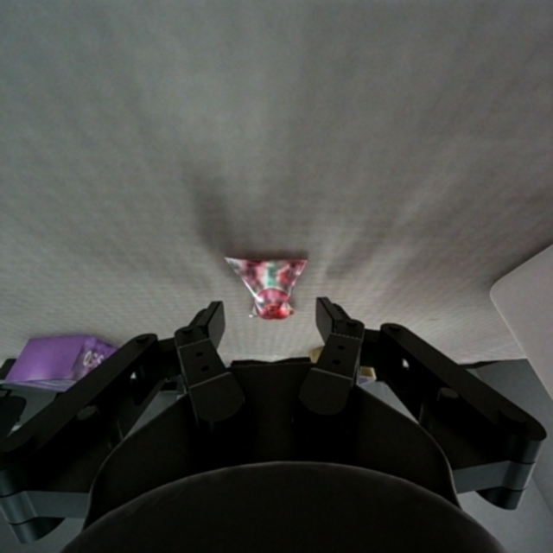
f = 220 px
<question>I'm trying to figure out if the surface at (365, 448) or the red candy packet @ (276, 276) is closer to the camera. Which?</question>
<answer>the surface at (365, 448)</answer>
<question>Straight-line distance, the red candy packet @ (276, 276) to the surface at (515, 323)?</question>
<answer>approximately 7.1 inches</answer>
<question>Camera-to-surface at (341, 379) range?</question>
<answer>approximately 2.4 inches</answer>
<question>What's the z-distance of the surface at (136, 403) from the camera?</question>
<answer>approximately 3.5 inches</answer>
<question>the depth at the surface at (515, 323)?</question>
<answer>approximately 6.3 inches</answer>
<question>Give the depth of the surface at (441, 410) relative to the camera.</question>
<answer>approximately 2.6 inches</answer>
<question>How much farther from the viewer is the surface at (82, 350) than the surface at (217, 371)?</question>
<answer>approximately 6.3 inches</answer>
